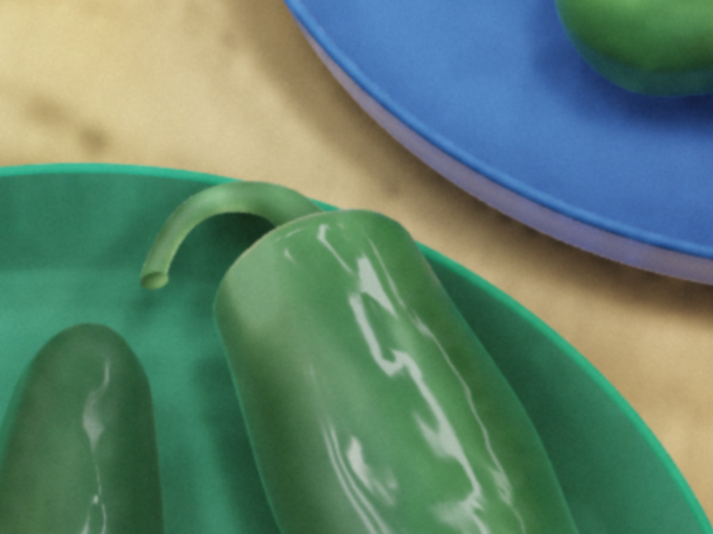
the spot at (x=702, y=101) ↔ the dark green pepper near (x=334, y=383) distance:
11 centimetres
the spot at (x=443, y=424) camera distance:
52 centimetres
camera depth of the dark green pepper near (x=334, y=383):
52 centimetres
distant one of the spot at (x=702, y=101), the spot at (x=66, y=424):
The spot at (x=702, y=101)
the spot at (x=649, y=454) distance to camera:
54 centimetres
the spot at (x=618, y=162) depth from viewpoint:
60 centimetres
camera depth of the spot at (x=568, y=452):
55 centimetres
